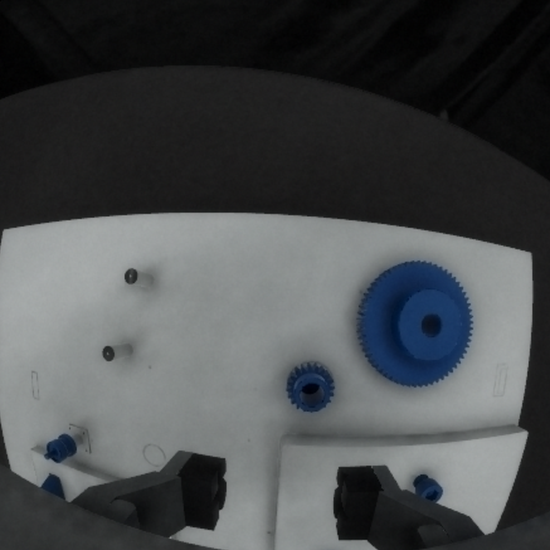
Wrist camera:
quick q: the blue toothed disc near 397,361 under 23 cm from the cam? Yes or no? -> yes
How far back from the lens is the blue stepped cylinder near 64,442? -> 12.0 cm
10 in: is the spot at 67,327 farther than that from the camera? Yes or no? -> no
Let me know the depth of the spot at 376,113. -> 16.4 cm
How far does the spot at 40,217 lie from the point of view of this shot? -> 17.0 cm
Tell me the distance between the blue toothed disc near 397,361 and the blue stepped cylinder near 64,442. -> 19.1 cm
